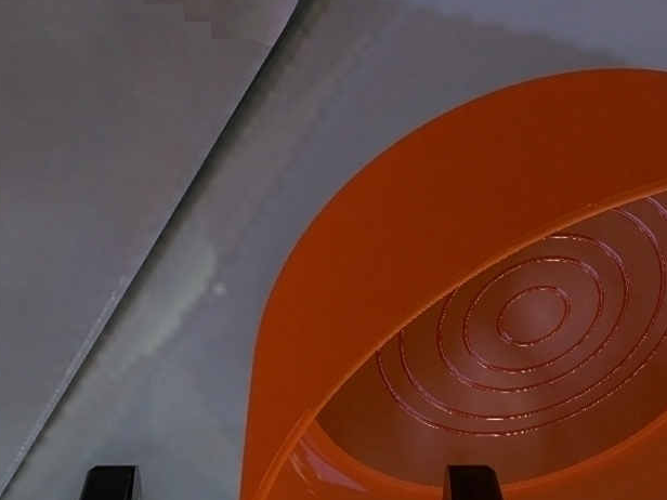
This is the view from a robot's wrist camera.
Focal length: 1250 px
What's the z-distance of pixel (x=90, y=152) from the camera? Report lengths in m.
0.174 metres.
Quick one: depth of pixel (x=174, y=328)? Report lengths in m.
0.195 metres.
I need to know which of pixel (x=179, y=456) and pixel (x=113, y=227) is farther from the camera.
Pixel (x=179, y=456).
